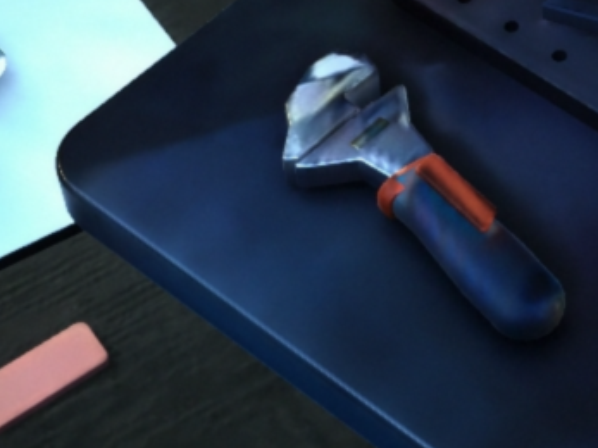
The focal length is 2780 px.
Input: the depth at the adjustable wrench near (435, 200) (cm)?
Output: 104 cm
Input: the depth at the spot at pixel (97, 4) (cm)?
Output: 134 cm
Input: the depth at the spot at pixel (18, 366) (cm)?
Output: 199 cm
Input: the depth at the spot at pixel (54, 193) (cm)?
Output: 127 cm
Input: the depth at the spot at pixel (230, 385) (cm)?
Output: 197 cm
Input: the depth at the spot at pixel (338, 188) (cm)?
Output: 107 cm
